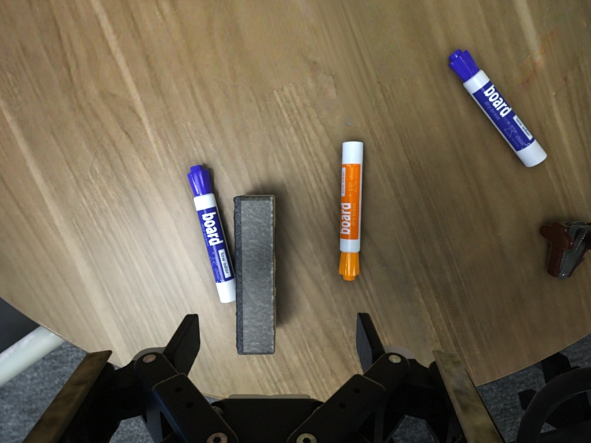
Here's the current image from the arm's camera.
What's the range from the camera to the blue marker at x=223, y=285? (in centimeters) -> 29.0
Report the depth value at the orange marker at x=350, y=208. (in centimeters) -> 28.8
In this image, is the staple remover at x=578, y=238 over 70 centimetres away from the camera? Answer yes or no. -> No
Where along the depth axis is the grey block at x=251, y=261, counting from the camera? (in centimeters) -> 25.5
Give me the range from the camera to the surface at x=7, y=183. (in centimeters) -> 29.2
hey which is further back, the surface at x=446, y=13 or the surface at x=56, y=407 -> surface at x=446, y=13
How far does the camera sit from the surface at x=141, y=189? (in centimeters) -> 29.7
